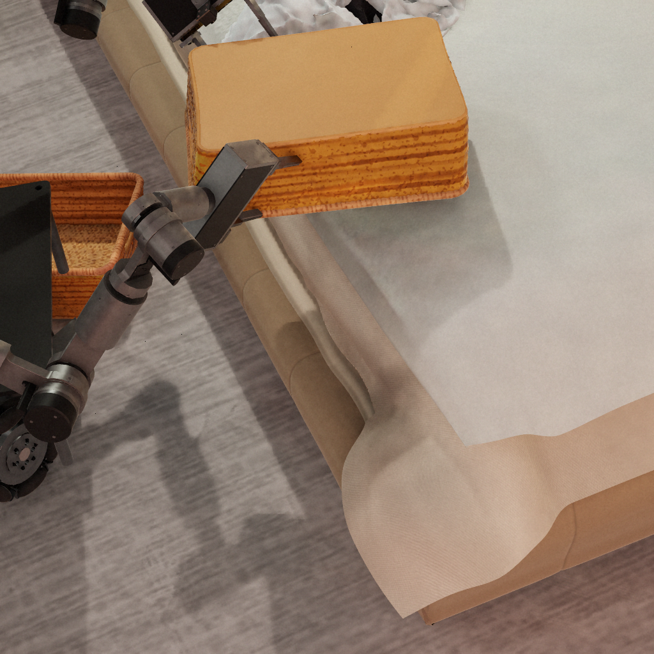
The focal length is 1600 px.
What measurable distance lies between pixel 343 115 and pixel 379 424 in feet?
1.44

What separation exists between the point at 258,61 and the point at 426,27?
0.837 feet

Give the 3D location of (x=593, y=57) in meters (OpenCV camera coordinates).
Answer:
(0.418, -0.422, 2.517)

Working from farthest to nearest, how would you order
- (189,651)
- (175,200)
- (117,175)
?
(117,175) → (189,651) → (175,200)

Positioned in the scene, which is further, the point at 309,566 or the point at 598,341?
the point at 309,566

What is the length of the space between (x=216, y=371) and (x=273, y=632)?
1.896 feet

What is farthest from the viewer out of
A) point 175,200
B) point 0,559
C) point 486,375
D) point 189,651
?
point 0,559

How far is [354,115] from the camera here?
2213 mm

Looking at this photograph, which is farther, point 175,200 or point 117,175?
point 117,175

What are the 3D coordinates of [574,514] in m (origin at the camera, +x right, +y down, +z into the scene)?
(0.339, 0.257, 2.201)

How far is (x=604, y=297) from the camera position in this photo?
2177 millimetres

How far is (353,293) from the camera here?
236.6 cm

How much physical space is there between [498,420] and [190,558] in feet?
2.03

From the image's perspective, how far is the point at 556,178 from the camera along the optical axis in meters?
2.31

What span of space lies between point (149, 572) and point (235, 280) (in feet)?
1.63

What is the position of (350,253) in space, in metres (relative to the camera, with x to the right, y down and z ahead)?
(0.035, -0.107, 2.339)

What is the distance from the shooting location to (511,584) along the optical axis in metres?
2.30

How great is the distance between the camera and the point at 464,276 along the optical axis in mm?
2215

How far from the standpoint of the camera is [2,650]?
2.41 metres

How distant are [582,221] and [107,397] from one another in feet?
3.12

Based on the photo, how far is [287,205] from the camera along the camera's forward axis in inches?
88.32

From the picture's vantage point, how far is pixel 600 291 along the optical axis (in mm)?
2180

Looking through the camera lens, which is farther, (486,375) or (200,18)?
(200,18)
